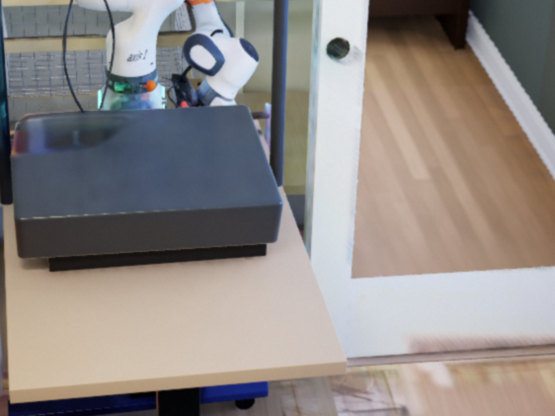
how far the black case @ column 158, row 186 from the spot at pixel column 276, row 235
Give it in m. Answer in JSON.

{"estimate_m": 0.26}

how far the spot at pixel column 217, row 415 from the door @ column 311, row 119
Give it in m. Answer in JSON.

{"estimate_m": 0.83}

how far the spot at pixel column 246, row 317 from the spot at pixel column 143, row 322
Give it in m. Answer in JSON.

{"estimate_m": 0.20}

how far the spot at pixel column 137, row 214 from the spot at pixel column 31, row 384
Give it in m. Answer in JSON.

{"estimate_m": 0.40}

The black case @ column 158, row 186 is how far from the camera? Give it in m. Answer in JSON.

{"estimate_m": 2.82}

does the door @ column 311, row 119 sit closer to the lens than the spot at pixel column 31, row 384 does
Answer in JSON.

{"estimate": false}

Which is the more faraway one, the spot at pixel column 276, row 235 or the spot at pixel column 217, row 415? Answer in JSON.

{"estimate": "spot at pixel column 217, row 415"}

